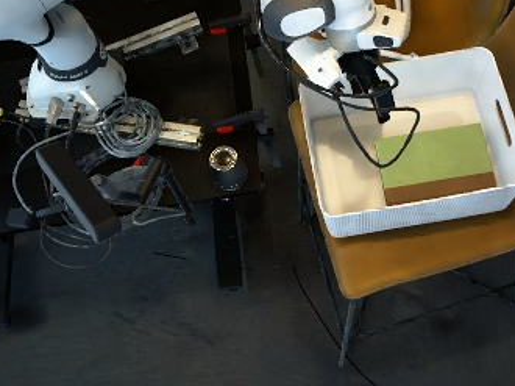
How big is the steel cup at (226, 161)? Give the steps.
Real size ~ 9.1 cm
Edge pixels: (223, 147), (233, 188)
Size in the image = sqrt((233 - 223)**2 + (188 - 147)**2) = 42 px
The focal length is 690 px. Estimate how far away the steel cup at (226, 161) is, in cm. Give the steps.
Depth = focal length * real size / size in the image = 690 * 9.1 / 42 = 149.5 cm
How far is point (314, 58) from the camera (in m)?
1.11
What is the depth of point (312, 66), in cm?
110.5
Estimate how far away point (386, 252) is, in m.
1.34
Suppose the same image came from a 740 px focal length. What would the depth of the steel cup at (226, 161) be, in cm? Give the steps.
Depth = focal length * real size / size in the image = 740 * 9.1 / 42 = 160.3 cm
